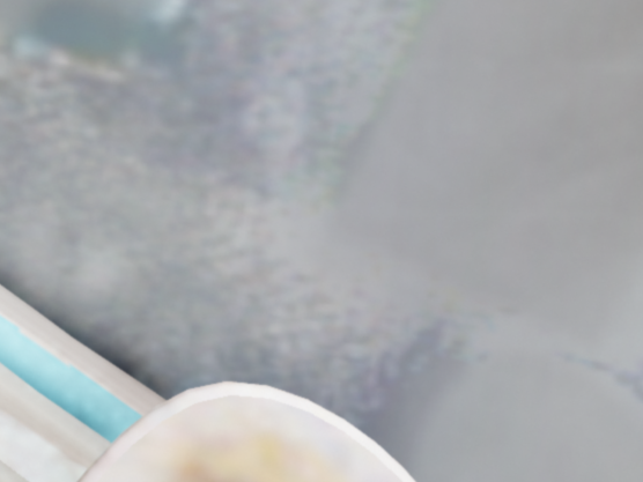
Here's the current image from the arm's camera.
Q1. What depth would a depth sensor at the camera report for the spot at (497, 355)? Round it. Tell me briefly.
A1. Estimated at 22cm.

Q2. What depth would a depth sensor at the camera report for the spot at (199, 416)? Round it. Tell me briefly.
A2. Estimated at 11cm.

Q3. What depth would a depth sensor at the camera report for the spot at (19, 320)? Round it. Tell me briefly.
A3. Estimated at 20cm.

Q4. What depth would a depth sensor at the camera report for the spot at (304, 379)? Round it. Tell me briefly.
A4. Estimated at 22cm.

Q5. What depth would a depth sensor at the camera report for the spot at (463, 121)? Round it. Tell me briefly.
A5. Estimated at 22cm.

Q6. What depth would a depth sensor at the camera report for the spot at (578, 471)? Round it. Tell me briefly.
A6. Estimated at 23cm.

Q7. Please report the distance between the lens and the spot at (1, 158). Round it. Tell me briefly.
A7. 21cm.

